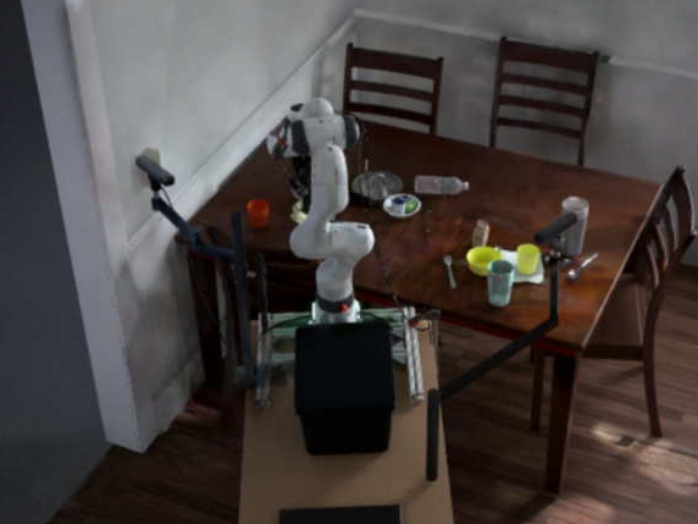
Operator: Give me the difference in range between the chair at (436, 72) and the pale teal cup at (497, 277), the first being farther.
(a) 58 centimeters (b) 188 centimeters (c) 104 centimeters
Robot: (c)
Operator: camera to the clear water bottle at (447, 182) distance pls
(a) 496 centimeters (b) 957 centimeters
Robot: (a)
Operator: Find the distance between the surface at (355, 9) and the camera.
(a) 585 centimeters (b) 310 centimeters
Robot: (a)
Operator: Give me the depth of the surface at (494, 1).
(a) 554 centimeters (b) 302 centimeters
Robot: (a)
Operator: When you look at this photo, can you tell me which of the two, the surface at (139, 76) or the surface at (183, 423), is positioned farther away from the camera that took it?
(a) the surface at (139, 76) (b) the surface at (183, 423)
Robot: (b)
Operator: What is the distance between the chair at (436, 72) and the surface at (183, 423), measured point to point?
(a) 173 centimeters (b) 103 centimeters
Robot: (a)
